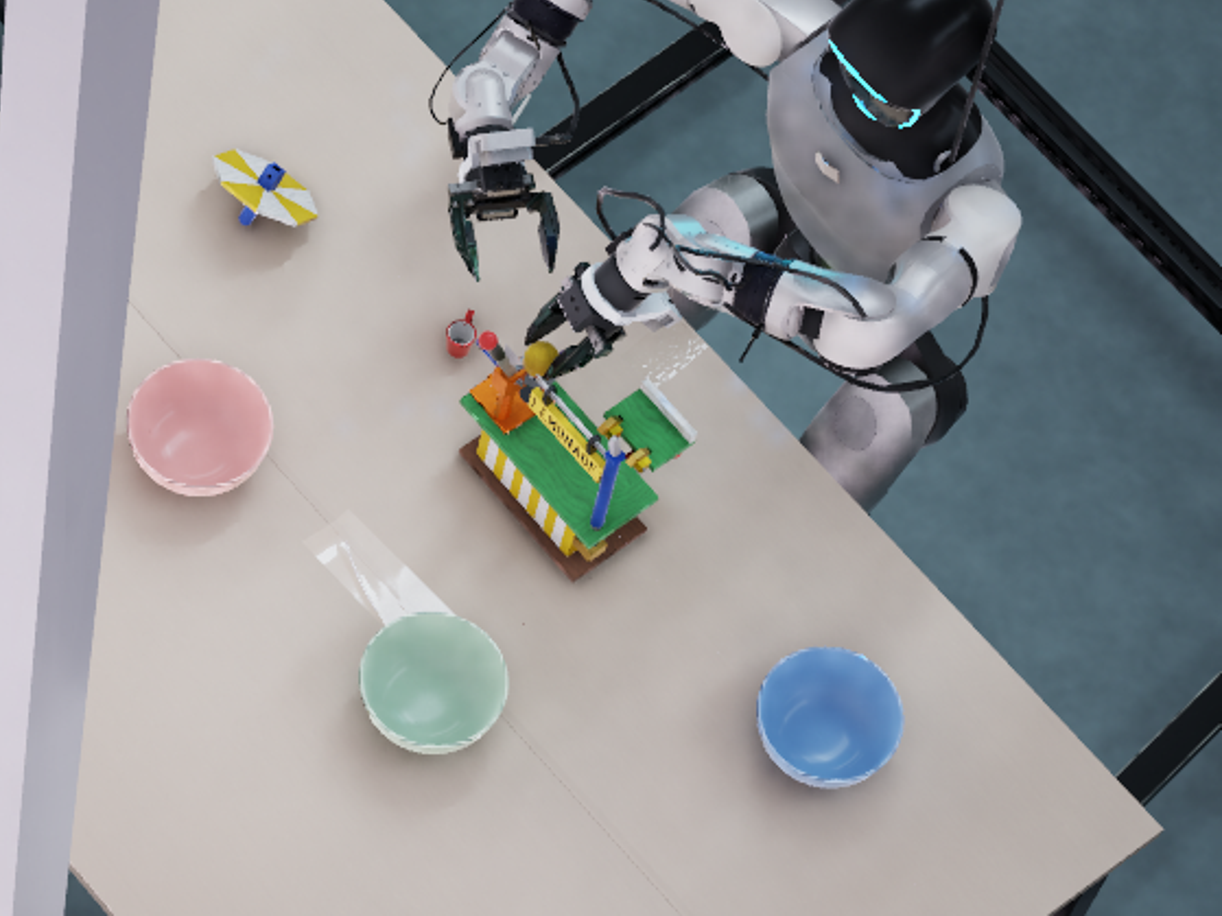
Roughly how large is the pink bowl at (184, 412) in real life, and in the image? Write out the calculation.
Real size: about 13.0 cm
Edges: (127, 427), (272, 427)
Apparent size = 272 - 127 = 145 px
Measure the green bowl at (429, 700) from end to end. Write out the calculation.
Real size: about 13.1 cm
Edges: (359, 683), (508, 683)
Apparent size = 508 - 359 = 149 px
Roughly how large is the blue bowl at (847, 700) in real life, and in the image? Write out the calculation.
Real size: about 13.1 cm
Edges: (756, 717), (905, 717)
Apparent size = 905 - 756 = 149 px
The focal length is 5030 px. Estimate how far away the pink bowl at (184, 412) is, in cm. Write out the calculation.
Depth = focal length * real size / apparent size = 5030 * 13.0 / 145 = 451.0 cm
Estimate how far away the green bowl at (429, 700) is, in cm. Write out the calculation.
Depth = focal length * real size / apparent size = 5030 * 13.1 / 149 = 442.2 cm
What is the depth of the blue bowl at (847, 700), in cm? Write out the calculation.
Depth = focal length * real size / apparent size = 5030 * 13.1 / 149 = 442.2 cm
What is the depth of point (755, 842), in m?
4.432
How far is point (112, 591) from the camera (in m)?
4.472
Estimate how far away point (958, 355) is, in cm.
558.6
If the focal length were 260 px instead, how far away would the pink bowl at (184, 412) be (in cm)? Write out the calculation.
Depth = focal length * real size / apparent size = 260 * 13.0 / 145 = 23.3 cm
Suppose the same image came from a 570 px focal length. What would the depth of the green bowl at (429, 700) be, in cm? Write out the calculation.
Depth = focal length * real size / apparent size = 570 * 13.1 / 149 = 50.1 cm
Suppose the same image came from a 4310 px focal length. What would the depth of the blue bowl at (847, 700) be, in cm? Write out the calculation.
Depth = focal length * real size / apparent size = 4310 * 13.1 / 149 = 378.9 cm
